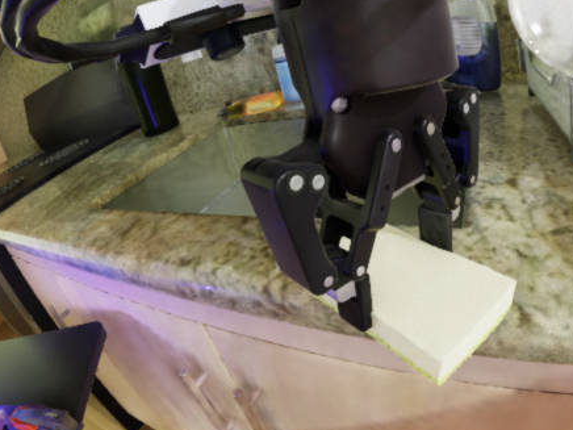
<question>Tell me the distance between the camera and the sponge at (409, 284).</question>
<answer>19.3 centimeters</answer>
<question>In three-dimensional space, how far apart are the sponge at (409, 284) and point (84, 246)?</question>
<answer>36.2 centimeters</answer>
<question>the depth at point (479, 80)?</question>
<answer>55.4 centimeters</answer>
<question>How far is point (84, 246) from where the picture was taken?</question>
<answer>39.2 centimeters</answer>
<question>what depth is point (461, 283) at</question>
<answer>18.3 centimeters</answer>
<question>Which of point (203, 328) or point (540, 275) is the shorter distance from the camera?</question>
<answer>point (540, 275)</answer>
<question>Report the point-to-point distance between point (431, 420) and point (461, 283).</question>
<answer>20.0 centimeters</answer>
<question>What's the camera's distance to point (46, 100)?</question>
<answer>119.8 centimeters</answer>
